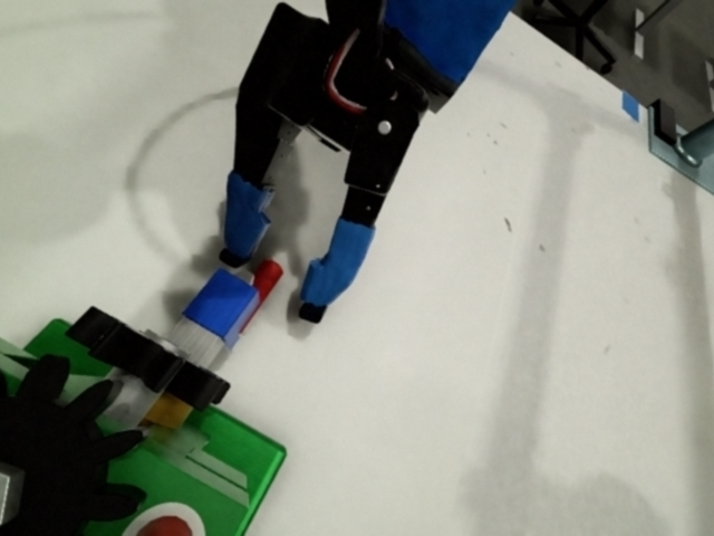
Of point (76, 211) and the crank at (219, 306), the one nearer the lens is the crank at (219, 306).
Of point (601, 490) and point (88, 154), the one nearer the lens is point (88, 154).
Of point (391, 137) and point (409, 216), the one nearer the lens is point (391, 137).
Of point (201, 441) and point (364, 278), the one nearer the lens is point (201, 441).
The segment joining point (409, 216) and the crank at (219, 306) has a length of 138 mm.
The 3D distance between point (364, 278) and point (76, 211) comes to 146 mm.
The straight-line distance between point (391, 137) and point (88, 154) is 157 mm.
